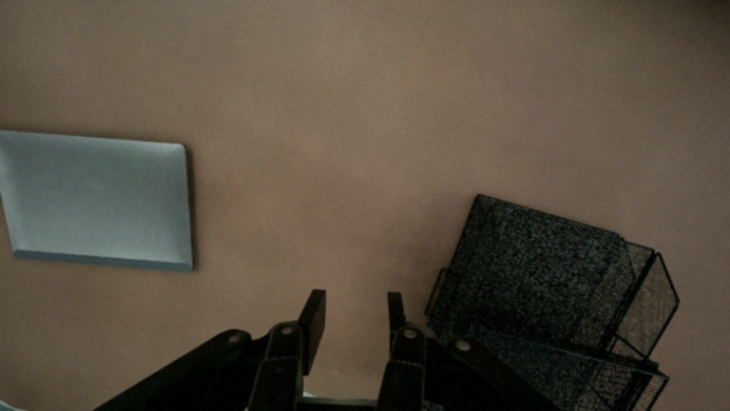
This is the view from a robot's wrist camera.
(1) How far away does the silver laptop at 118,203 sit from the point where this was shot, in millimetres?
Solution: About 474 mm
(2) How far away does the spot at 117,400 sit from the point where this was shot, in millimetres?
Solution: About 81 mm
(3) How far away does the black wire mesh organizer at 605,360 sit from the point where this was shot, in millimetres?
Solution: About 355 mm
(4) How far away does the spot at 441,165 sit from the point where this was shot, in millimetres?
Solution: About 464 mm
